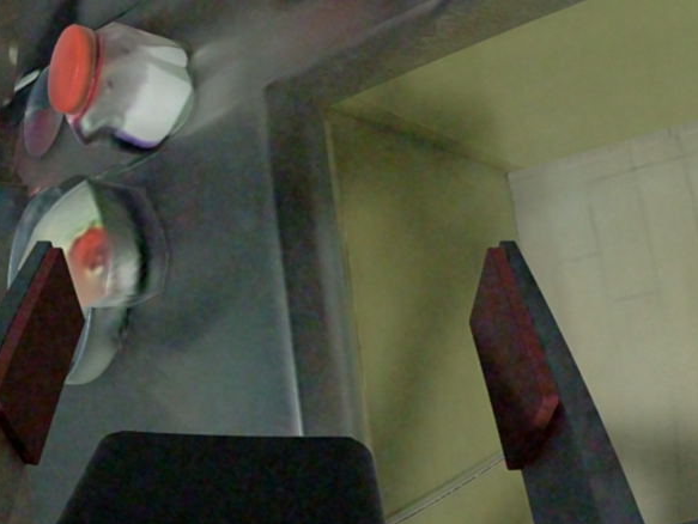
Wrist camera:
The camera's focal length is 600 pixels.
<question>Give me the range from the camera to the spot at pixel (520, 226). In mm, please.</question>
<answer>1162</answer>
<question>how far away is the spot at pixel (111, 297) from the camera in this shot
In mm, please.</question>
<answer>543</answer>
<question>checking depth order, the spot at pixel (247, 215) or the spot at pixel (615, 268) nearer the camera?</question>
<answer>spot at pixel (247, 215)</answer>
<question>I want to know how far the spot at pixel (360, 395) is from the camera. In mm, please.</question>
<answer>582</answer>
<question>What's the as-the-crow-flies distance from the spot at pixel (111, 297) to the spot at pixel (247, 215)? In mm, please.</question>
<answer>161</answer>
<question>I'm wondering how far the spot at pixel (520, 226) is from the spot at pixel (320, 358). In mm, please.</question>
<answer>773</answer>
